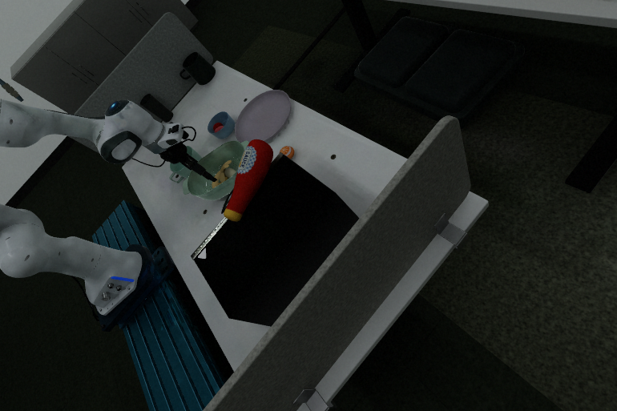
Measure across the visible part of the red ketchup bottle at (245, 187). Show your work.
Actual size ≈ 21.8 cm
Edge pixels: (233, 220), (263, 141)
Apparent size = √((263 − 233)² + (220 − 141)²) = 85 px
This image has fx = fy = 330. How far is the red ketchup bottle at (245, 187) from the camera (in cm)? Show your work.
Distance = focal length × actual size ÷ apparent size = 330 × 21.8 ÷ 85 = 84.6 cm
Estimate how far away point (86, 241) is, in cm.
101.7
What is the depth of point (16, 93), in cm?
74.2
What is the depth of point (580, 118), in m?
1.310
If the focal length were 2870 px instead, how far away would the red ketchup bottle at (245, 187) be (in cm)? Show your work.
Distance = focal length × actual size ÷ apparent size = 2870 × 21.8 ÷ 85 = 736.1 cm
